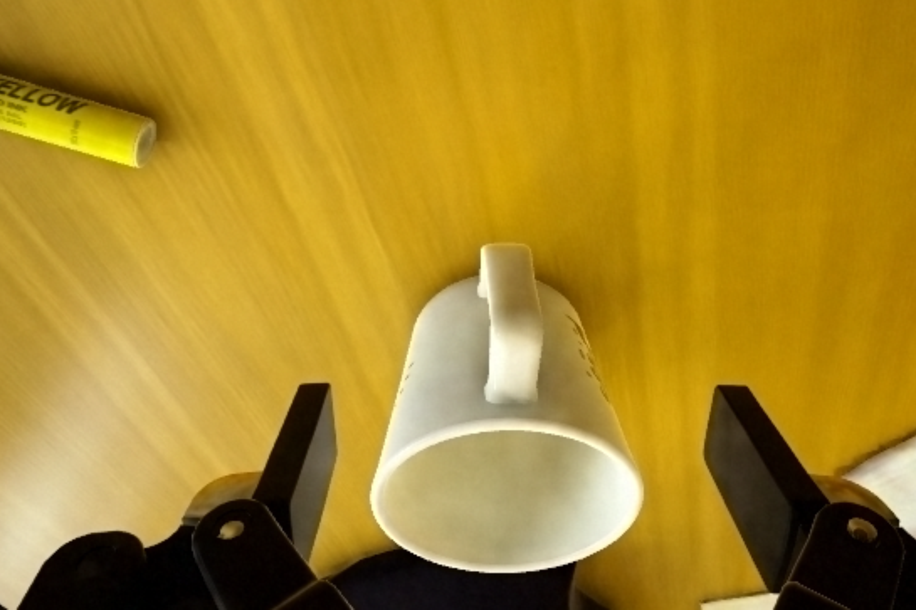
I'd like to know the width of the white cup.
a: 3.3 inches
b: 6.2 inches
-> a: 3.3 inches
